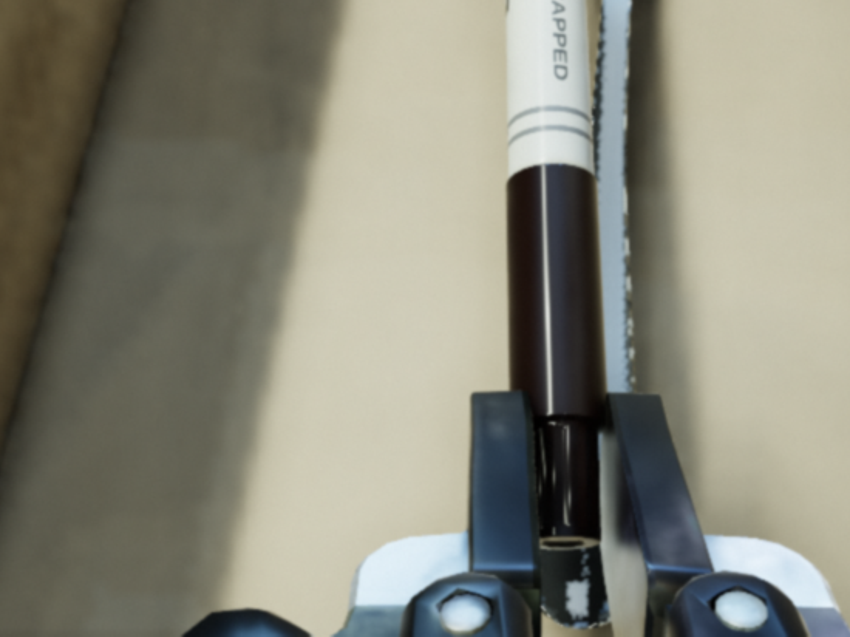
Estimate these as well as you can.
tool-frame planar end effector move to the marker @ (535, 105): left by 2 mm, up by 38 mm
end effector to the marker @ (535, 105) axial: 29 mm
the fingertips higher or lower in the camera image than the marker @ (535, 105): lower
